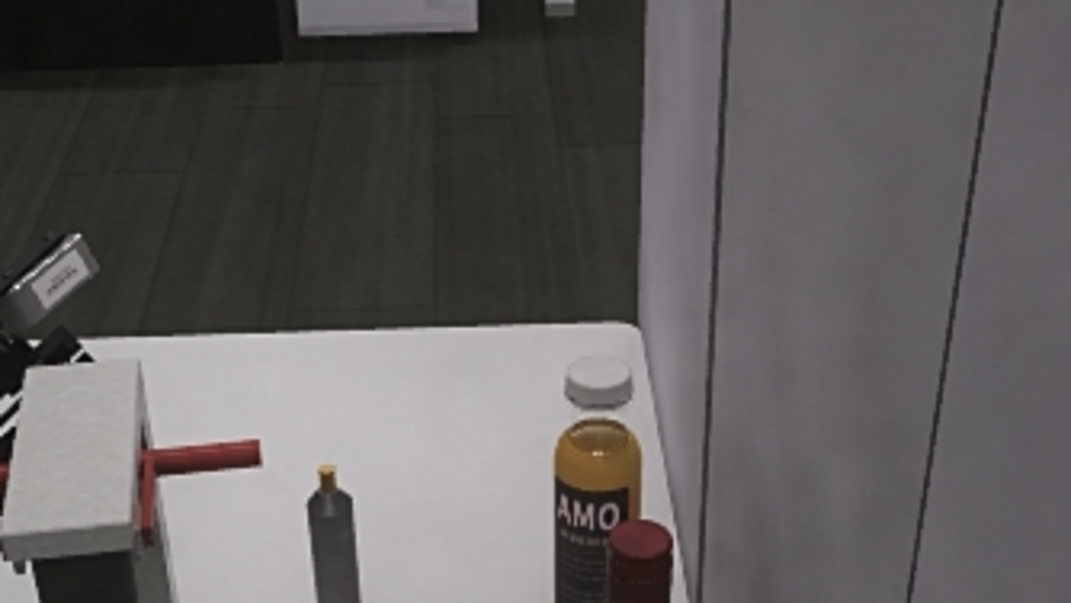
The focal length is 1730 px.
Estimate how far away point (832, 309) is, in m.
0.63
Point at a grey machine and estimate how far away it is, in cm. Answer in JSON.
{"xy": [94, 495], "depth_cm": 68.0}
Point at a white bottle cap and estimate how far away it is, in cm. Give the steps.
Pixel: (601, 392)
Edge pixels: (565, 383), (634, 383)
Apparent size = 634 − 565 = 69 px
Real size ≈ 3.9 cm
Depth = focal length × real size / apparent size = 1730 × 3.9 / 69 = 97.8 cm
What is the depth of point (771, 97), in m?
0.74
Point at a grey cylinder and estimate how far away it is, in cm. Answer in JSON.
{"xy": [335, 569], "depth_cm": 104.4}
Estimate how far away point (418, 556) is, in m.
1.15
